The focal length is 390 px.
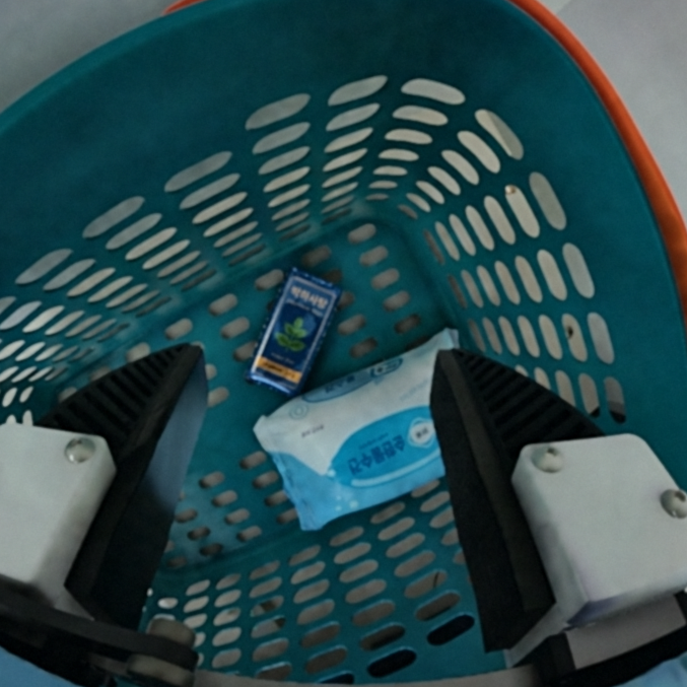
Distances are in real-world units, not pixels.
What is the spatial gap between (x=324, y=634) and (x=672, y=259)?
395 millimetres

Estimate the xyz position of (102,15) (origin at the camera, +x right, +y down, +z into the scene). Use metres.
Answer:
(-0.062, -0.085, 0.061)

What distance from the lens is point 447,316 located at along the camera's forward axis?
282mm

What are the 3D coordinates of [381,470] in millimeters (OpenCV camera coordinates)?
(24, 79, 232)

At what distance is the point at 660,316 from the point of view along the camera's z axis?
11.4 cm

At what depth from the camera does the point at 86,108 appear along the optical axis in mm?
61

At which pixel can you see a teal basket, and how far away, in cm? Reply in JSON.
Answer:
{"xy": [15, 197], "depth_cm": 7.0}

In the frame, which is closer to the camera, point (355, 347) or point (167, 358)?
point (167, 358)

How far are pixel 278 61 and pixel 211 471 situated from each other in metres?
0.265

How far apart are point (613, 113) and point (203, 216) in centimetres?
25.2

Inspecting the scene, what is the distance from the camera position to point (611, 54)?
0.141 metres

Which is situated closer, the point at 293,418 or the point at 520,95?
the point at 520,95

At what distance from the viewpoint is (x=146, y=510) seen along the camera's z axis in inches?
2.66

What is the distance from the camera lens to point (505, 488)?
68 millimetres

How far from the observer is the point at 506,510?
0.206ft

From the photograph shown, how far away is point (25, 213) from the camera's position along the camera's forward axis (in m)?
0.078

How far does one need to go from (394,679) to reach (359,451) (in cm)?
13.4

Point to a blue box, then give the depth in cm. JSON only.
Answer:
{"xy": [285, 355], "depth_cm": 24.6}

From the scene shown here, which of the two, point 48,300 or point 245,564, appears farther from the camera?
point 245,564
